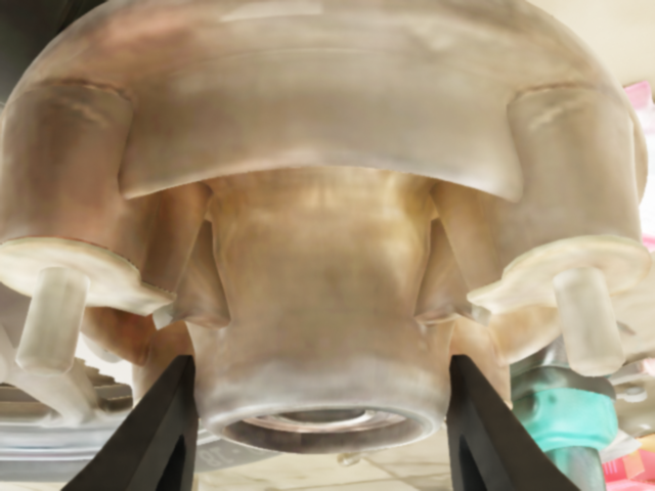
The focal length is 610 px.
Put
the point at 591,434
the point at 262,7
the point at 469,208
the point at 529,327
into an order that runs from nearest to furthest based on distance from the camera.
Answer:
the point at 262,7 → the point at 469,208 → the point at 529,327 → the point at 591,434

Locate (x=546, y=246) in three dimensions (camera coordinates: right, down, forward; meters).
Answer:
(0.030, 0.000, 0.084)

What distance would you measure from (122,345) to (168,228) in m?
0.057

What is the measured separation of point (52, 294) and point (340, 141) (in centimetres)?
4.5

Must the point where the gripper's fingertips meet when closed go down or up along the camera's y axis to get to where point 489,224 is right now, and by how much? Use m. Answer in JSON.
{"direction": "up", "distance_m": 0.030}

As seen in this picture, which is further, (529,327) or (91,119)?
(529,327)

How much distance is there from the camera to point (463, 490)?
0.368ft

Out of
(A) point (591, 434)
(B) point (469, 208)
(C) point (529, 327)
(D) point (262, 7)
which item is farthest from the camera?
(A) point (591, 434)

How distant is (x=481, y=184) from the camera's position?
0.279 ft

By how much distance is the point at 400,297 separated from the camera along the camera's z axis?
10.5 cm

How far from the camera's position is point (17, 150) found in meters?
0.087

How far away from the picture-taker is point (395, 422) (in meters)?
0.126

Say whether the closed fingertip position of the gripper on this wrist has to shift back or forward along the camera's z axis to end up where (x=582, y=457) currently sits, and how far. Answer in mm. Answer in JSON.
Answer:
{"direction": "forward", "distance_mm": 270}

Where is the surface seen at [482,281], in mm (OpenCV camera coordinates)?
(25, 6, 96)

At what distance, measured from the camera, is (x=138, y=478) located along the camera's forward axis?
0.089 metres

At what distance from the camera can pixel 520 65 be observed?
0.089 m

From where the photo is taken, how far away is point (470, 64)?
0.293ft

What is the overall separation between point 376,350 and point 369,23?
0.165 ft

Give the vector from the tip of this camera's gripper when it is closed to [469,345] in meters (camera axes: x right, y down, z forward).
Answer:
(0.036, -0.002, 0.026)

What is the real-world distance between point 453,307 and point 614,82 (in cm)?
4.4

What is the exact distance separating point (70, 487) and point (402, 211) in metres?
0.067

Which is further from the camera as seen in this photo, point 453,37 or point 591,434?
point 591,434

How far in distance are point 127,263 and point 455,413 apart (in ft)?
0.225

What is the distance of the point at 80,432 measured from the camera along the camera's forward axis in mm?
511

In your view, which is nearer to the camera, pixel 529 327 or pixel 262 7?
pixel 262 7

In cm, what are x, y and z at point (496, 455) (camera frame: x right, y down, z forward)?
(2.5, 3.2, 9.1)

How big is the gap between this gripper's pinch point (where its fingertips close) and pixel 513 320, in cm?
5.2
